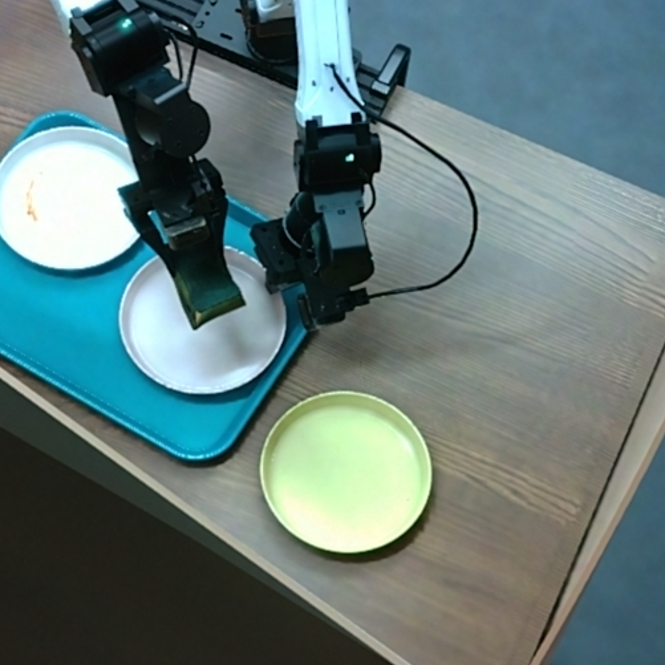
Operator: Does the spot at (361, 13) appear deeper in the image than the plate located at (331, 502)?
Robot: Yes
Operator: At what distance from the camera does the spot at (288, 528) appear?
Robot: 1.97 m
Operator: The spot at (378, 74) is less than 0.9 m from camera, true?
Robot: No
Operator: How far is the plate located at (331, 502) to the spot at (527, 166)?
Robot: 0.49 m
